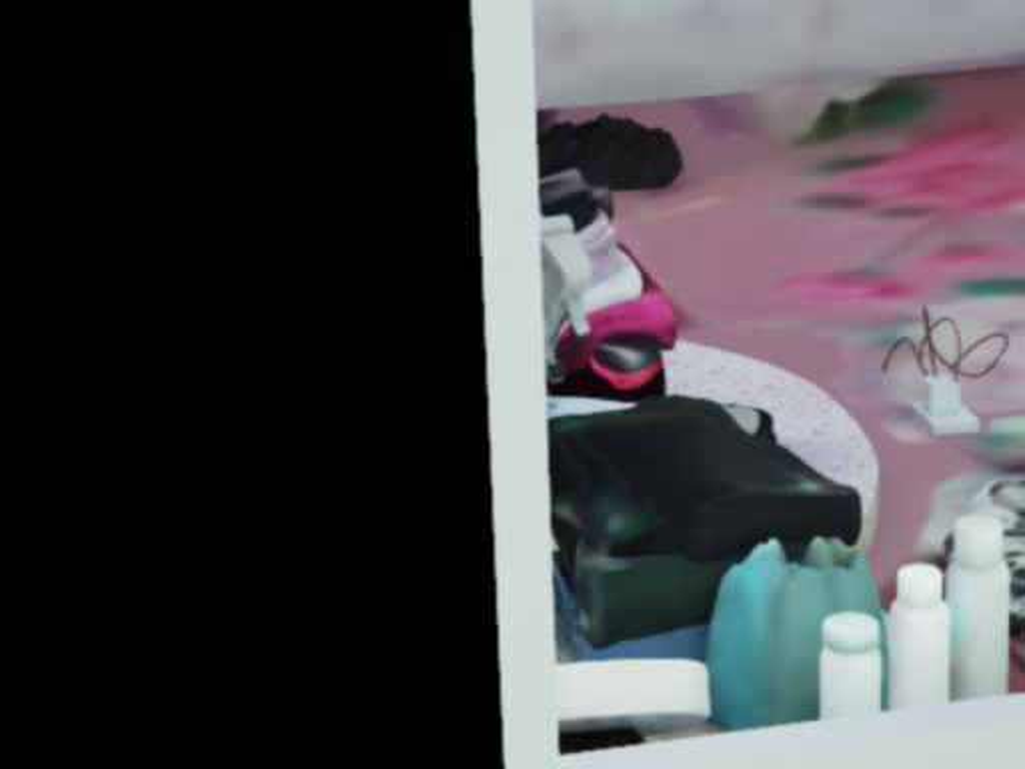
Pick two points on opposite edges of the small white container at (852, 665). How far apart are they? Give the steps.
Actual span: about 5.8 cm
Opposite edges: (820, 665), (880, 665)
Span in pixels = 880 - 820 = 60 px
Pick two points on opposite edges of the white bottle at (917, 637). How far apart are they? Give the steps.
Actual span: about 5.8 cm
Opposite edges: (888, 637), (948, 637)
Span in pixels = 948 - 888 = 60 px
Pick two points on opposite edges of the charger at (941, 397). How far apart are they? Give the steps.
Actual span: about 9.0 cm
Opposite edges: (940, 374), (945, 434)
Span in pixels = sqrt((945 - 940)^2 + (434 - 374)^2) = 60 px
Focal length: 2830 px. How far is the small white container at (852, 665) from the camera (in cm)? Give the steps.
Depth = focal length * actual span / span in pixels = 2830 * 5.8 / 60 = 273.6 cm
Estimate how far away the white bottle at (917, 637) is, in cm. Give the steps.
Depth = focal length * actual span / span in pixels = 2830 * 5.8 / 60 = 273.6 cm
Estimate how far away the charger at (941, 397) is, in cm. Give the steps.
Depth = focal length * actual span / span in pixels = 2830 * 9.0 / 60 = 424.5 cm
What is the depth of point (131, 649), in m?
2.274
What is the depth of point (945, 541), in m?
3.655
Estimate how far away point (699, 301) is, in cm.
465.5
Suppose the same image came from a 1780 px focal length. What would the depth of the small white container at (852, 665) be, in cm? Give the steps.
Depth = focal length * actual span / span in pixels = 1780 * 5.8 / 60 = 172.1 cm
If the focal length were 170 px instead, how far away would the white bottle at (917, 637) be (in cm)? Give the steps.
Depth = focal length * actual span / span in pixels = 170 * 5.8 / 60 = 16.4 cm
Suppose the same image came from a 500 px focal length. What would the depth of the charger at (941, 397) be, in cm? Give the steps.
Depth = focal length * actual span / span in pixels = 500 * 9.0 / 60 = 75.0 cm
